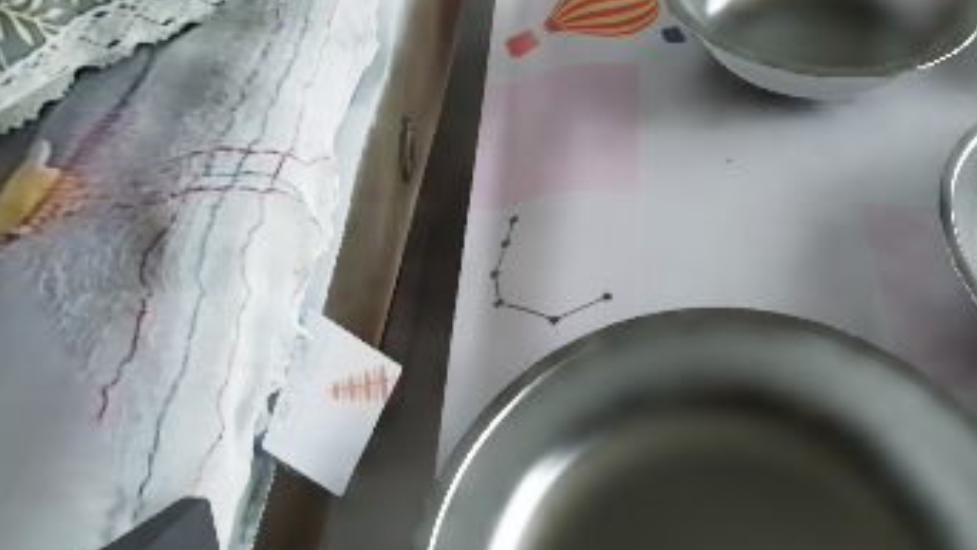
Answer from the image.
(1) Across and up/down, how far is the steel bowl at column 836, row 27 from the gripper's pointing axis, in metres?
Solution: right: 0.121 m and down: 0.042 m
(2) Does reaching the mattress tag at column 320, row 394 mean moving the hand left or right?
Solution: left
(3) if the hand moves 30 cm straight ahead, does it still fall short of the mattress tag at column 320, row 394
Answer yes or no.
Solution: no
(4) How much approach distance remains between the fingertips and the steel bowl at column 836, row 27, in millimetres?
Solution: 402 mm
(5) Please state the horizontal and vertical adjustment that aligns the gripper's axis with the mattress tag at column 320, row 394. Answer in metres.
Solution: left: 0.101 m and down: 0.111 m
